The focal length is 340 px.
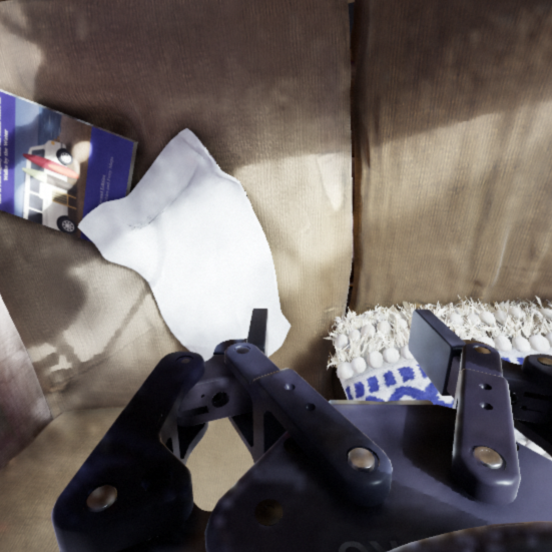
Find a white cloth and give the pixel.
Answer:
[169,240]

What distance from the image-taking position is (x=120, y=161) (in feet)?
1.450

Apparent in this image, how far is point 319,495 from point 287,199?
397 mm

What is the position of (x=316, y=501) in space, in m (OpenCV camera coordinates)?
(0.008, 0.043, 0.066)

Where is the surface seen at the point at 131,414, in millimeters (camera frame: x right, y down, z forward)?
(-35, 34, 86)

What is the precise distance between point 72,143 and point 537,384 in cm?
51.2

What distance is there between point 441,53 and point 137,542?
452 millimetres

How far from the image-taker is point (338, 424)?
0.077m

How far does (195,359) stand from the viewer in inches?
4.34

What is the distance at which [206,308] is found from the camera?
49.9 cm

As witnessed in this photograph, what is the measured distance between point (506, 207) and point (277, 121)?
0.975 feet

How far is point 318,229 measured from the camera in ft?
1.505

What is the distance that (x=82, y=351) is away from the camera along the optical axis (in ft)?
1.954

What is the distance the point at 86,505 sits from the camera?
6.3cm

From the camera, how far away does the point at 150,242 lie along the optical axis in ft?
1.572

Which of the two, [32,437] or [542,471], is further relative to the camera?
[32,437]

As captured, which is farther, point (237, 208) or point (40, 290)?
point (40, 290)

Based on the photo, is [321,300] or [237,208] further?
[321,300]
